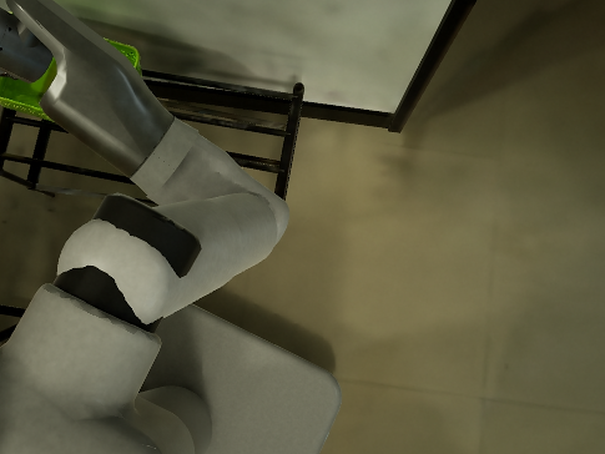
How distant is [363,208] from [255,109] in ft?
1.233

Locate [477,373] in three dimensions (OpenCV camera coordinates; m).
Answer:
(0.420, 0.353, 1.637)

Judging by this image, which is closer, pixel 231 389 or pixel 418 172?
pixel 231 389

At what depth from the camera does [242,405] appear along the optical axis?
1.354 m

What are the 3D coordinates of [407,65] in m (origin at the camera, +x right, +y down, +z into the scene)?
(0.216, -0.334, 1.402)

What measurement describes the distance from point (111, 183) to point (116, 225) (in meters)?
1.255

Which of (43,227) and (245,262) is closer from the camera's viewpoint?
(245,262)

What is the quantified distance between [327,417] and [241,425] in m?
0.172

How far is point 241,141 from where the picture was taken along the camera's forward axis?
172.1cm

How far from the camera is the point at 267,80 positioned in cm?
156.7

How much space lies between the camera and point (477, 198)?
5.642ft

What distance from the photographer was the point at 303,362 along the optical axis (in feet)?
4.535

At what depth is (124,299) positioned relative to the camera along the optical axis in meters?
0.476

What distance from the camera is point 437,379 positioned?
1630 millimetres

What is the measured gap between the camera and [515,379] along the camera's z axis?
1.638 meters

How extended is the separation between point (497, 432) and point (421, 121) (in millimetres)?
786

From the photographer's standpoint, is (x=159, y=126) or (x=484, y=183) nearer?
(x=159, y=126)
